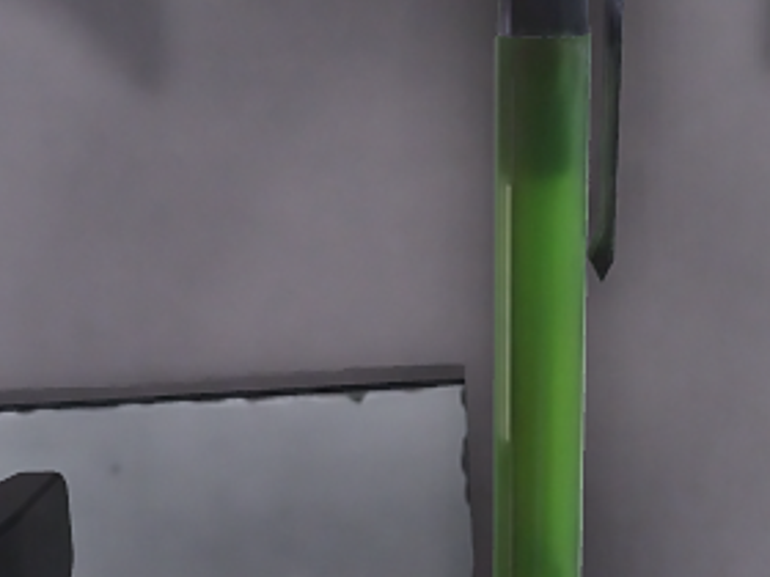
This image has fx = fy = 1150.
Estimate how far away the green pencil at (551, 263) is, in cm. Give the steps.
Physical size ≈ 1.6 cm
Opposite edges: (495, 262), (612, 265)
Size in the image = √((612 − 495)² + (265 − 262)²) = 117 px
Distance = focal length × physical size / size in the image = 1150 × 1.6 / 117 = 15.7 cm
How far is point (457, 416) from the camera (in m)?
0.163
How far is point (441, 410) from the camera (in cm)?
16.3
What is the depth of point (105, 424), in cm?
16.3
